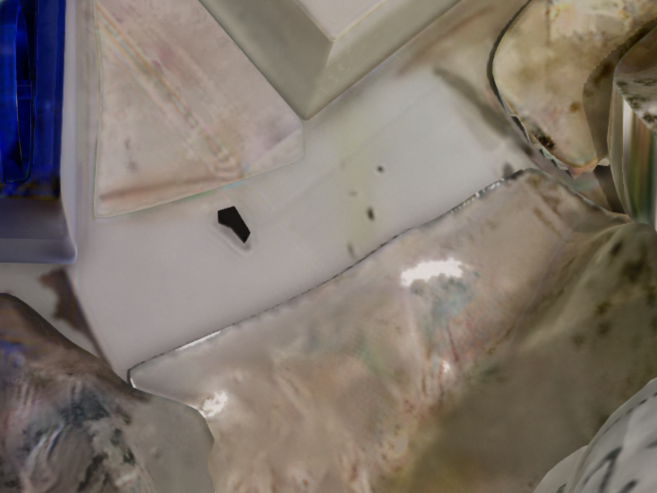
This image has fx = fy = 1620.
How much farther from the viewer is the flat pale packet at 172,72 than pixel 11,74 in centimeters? Around 10.9 cm.
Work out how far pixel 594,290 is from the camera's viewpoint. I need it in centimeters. Around 66.5 cm.
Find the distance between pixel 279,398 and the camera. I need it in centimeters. Around 65.5 cm.
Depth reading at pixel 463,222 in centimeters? Around 69.8 cm.
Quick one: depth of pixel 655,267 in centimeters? Around 65.8 cm.
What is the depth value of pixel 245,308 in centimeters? Around 68.4 cm.
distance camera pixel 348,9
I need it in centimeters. Around 61.1 cm.
